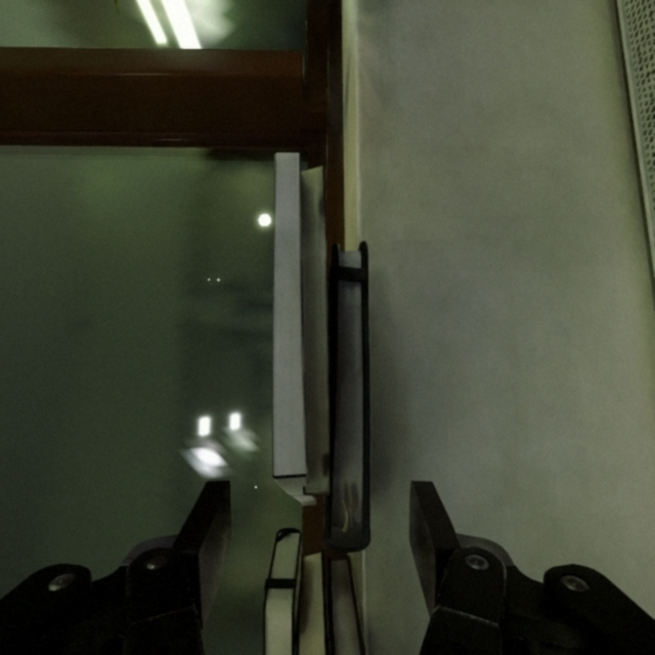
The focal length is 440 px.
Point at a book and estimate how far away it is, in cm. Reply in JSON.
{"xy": [285, 202], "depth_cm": 17.3}
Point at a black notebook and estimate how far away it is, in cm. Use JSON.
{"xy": [278, 643], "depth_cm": 23.4}
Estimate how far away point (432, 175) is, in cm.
29.3
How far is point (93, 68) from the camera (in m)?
0.419
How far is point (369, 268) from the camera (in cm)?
28.1
